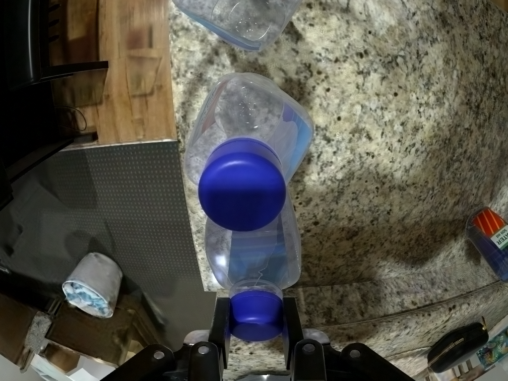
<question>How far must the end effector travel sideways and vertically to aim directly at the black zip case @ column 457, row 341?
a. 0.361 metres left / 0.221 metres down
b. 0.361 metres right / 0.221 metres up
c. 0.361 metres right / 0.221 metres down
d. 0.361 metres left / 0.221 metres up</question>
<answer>c</answer>
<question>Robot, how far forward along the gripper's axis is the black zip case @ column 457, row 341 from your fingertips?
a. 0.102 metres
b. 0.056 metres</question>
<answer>a</answer>
